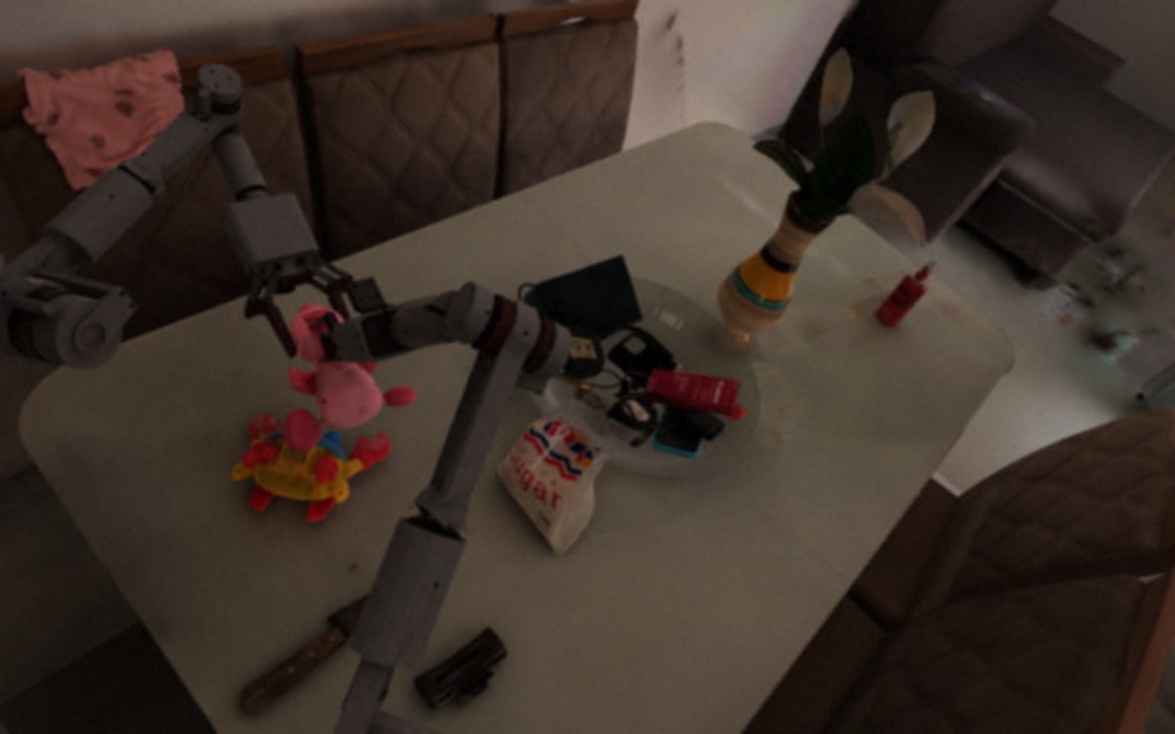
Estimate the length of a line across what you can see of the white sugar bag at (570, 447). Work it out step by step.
Real span ~ 16.3 cm
Edge pixels: (529, 516), (594, 409)
Span in pixels = sqrt((594 - 529)**2 + (516 - 409)**2) = 125 px
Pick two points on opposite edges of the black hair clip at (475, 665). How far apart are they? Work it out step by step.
Real span ~ 10.2 cm
Edge pixels: (425, 701), (504, 646)
Span in pixels = sqrt((504 - 425)**2 + (701 - 646)**2) = 96 px
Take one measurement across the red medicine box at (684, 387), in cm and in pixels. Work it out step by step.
Real span ~ 13.8 cm
Edge pixels: (649, 379), (735, 400)
Span in pixels = sqrt((735 - 649)**2 + (400 - 379)**2) = 89 px
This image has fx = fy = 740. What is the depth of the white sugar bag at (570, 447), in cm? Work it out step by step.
Depth = focal length * real span / span in pixels = 740 * 16.3 / 125 = 96.5 cm
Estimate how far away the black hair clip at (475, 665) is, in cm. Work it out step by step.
Depth = focal length * real span / span in pixels = 740 * 10.2 / 96 = 78.6 cm
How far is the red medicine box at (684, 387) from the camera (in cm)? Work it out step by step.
Depth = focal length * real span / span in pixels = 740 * 13.8 / 89 = 114.7 cm
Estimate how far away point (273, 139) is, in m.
1.238
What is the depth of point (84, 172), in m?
1.036
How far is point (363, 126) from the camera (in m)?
1.349
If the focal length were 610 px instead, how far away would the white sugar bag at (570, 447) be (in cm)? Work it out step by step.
Depth = focal length * real span / span in pixels = 610 * 16.3 / 125 = 79.5 cm
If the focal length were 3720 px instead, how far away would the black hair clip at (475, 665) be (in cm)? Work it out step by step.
Depth = focal length * real span / span in pixels = 3720 * 10.2 / 96 = 395.2 cm
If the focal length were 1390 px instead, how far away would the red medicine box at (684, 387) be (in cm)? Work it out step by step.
Depth = focal length * real span / span in pixels = 1390 * 13.8 / 89 = 215.5 cm
